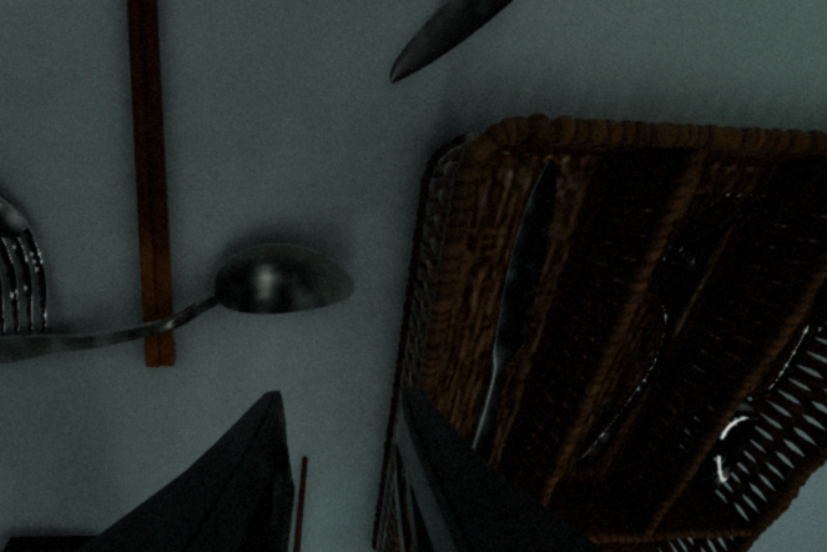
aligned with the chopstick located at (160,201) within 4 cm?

no

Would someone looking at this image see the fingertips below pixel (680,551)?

no

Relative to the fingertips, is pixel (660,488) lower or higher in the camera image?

lower

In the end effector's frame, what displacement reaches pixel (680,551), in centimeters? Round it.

right: 25 cm; down: 26 cm; forward: 12 cm

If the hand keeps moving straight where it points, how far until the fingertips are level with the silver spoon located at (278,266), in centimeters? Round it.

12 cm

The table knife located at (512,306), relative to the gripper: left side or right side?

right

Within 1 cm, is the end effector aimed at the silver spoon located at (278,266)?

no

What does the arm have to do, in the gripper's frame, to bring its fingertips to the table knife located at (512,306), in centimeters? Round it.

right: 9 cm; down: 4 cm; forward: 12 cm

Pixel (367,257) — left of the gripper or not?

no

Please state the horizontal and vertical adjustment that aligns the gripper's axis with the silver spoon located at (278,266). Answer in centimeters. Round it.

left: 3 cm; down: 2 cm

